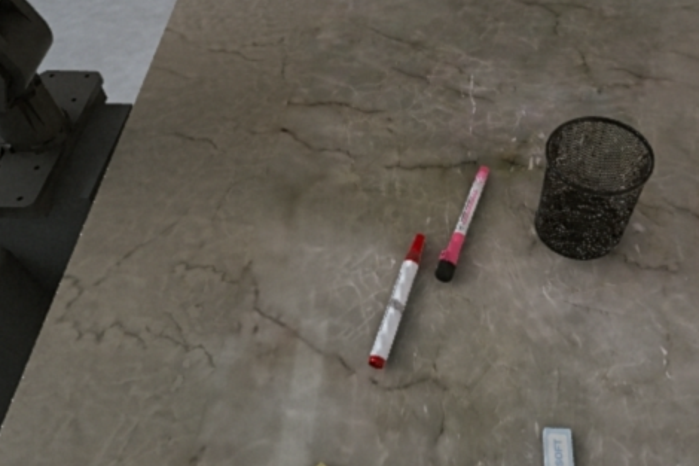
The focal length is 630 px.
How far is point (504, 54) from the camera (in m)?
0.762
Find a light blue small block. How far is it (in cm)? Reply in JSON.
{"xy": [558, 453], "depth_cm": 46.4}
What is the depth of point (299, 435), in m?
0.482
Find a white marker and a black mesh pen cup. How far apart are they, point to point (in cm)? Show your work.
White marker: pixel (400, 301), depth ≈ 53.8 cm
Black mesh pen cup: pixel (552, 231), depth ≈ 57.0 cm
Offset across the image ≈ 14.8 cm
Depth offset = 57.0 − 53.8 = 3.2 cm
Straight-line distance = √(offset across the image² + depth offset²) = √(14.8² + 3.2²) = 15.1 cm
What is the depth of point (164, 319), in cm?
54.4
